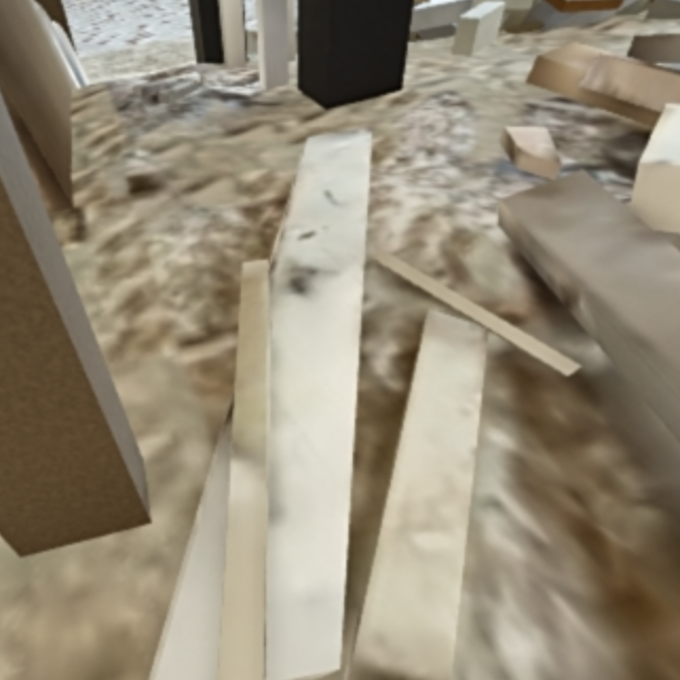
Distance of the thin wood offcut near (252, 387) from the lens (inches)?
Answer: 12.0 in
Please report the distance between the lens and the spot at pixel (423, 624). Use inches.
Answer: 8.6 in
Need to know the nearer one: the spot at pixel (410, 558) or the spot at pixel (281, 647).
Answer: the spot at pixel (281, 647)
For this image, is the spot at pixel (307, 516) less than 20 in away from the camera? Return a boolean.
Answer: true
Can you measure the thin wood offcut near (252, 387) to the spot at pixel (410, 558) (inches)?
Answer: 5.2 in
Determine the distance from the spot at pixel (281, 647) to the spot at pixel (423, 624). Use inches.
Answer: 2.5 in
